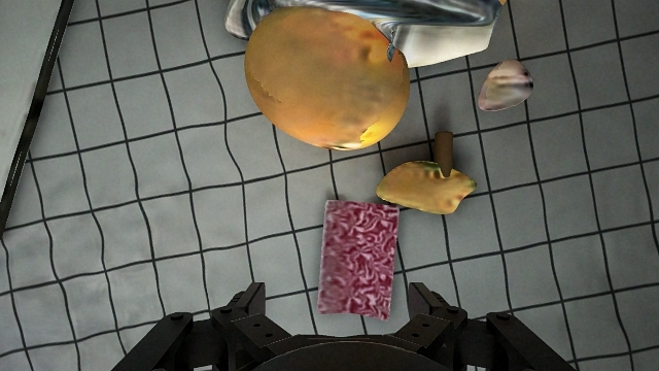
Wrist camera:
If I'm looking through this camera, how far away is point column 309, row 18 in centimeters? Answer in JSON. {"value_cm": 17.4}
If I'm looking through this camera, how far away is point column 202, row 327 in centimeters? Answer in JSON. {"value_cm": 13.6}
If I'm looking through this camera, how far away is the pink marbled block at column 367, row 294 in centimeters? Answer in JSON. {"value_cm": 25.1}
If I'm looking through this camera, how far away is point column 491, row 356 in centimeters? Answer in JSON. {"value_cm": 13.0}
